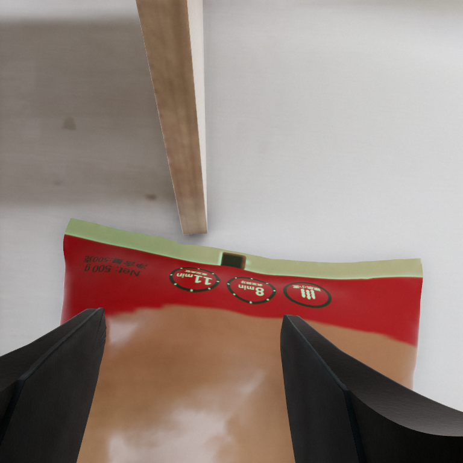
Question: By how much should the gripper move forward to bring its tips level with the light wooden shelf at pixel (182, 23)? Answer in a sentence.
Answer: Only counting the approach direction, the light wooden shelf at pixel (182, 23) is forward of the fingertip plane by 0.057 m.

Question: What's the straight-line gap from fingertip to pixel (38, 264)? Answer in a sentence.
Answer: The gap from the gripper tips to pixel (38, 264) is around 0.158 m.

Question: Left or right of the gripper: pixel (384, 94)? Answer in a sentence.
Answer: For alignment with pixel (384, 94), the direction of travel is right.

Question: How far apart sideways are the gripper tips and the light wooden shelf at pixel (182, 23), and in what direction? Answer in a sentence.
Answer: The off-center distance of the light wooden shelf at pixel (182, 23) from the gripper centerline is 0.002 m left.

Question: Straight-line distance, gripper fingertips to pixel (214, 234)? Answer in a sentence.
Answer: From the end effector fingertips to pixel (214, 234) it is 0.137 m.

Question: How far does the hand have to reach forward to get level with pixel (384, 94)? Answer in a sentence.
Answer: Ignoring sideways offset, pixel (384, 94) is ahead of the fingertips along the approach axis by 0.201 m.

